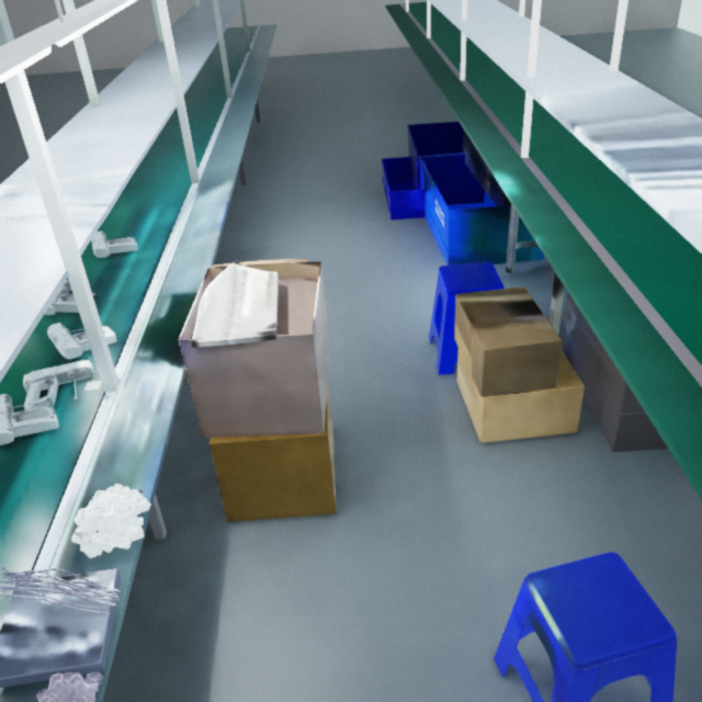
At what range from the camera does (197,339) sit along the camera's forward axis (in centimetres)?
234.0

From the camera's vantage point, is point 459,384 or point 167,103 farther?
point 167,103

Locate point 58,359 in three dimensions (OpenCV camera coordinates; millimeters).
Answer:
(-1068, 30, 2513)

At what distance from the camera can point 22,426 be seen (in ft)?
6.985

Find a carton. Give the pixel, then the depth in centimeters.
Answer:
(293, 376), 242.2 centimeters

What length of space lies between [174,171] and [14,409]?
2313 mm

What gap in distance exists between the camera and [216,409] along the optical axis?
251.1cm

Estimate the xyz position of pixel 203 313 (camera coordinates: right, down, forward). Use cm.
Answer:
(-53.4, -13.7, 249.0)

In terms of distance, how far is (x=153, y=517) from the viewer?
267.0 centimetres

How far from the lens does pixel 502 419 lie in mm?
3024

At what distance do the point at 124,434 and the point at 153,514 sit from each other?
65.5 cm

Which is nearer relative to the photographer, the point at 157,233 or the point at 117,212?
the point at 157,233

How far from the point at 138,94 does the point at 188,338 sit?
2.133 metres

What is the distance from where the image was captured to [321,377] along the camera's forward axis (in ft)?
8.459

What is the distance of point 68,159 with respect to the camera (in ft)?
9.758

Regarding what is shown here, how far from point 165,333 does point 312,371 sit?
0.624 meters

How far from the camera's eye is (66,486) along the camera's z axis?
1.959 metres
